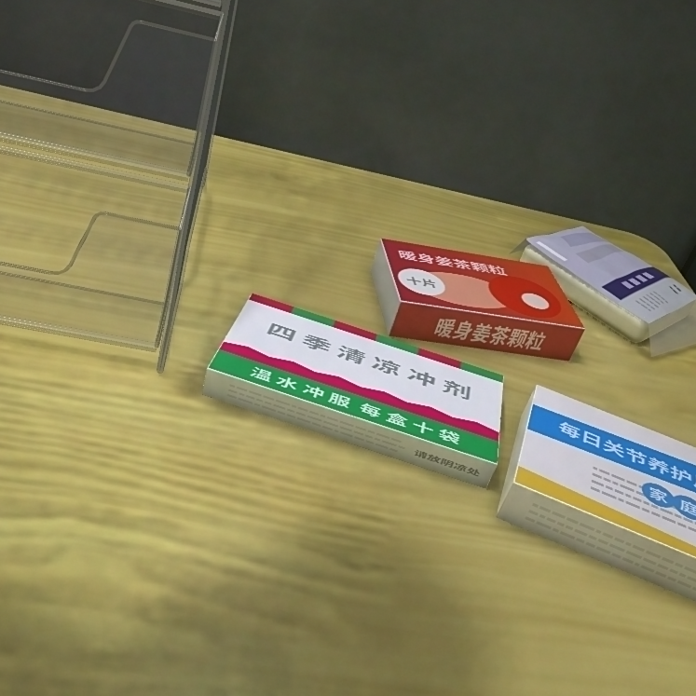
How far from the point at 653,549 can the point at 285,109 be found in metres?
0.41

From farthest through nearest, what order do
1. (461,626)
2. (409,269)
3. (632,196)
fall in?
(632,196) > (409,269) > (461,626)

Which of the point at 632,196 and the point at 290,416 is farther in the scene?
the point at 632,196

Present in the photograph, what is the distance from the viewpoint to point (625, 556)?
358 mm

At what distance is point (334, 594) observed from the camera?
12.34 inches

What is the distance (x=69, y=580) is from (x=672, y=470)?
0.857ft

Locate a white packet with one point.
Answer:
(618,295)

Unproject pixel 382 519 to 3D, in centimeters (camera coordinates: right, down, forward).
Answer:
(1.4, 6.9, 35.1)

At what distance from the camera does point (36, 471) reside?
324mm

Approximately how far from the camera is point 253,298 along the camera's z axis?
16.93 inches

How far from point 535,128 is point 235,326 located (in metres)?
0.34

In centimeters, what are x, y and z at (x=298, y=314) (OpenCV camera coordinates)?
(-2.4, -1.7, 42.9)

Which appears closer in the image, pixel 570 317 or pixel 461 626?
pixel 461 626

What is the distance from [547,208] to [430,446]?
359 millimetres

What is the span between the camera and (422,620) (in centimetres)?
31.4

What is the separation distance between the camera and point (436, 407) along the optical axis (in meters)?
0.40

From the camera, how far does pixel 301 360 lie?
1.307 ft

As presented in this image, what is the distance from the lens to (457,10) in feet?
1.95
